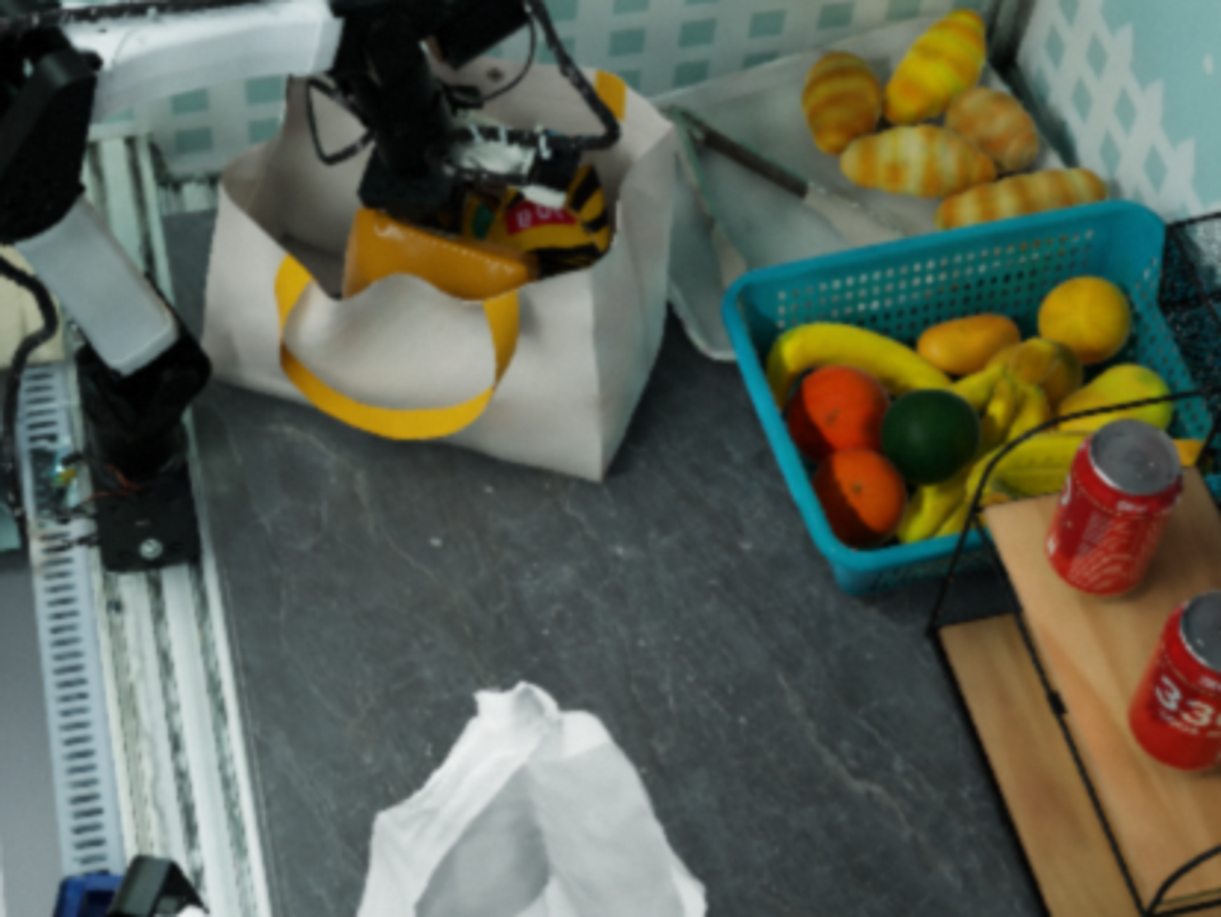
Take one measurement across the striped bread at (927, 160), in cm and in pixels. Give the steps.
Real size ≈ 11.8 cm
Opposite edges: (840, 160), (990, 160)
Size in pixels = 990 − 840 = 150 px
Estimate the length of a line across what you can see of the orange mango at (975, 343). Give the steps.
Real size ≈ 7.8 cm
Opposite edges: (920, 355), (1019, 335)
Size in pixels = √((1019 − 920)² + (355 − 335)²) = 101 px
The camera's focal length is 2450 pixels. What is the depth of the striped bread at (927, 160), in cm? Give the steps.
Distance = focal length × real size / size in pixels = 2450 × 11.8 / 150 = 192.7 cm
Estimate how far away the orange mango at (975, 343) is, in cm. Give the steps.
Distance = focal length × real size / size in pixels = 2450 × 7.8 / 101 = 189.2 cm
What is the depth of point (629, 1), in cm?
197.9
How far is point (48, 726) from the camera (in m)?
1.65
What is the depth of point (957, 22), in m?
2.02
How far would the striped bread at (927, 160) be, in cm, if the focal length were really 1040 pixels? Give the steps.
Distance = focal length × real size / size in pixels = 1040 × 11.8 / 150 = 81.8 cm
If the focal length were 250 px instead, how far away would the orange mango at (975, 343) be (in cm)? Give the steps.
Distance = focal length × real size / size in pixels = 250 × 7.8 / 101 = 19.3 cm
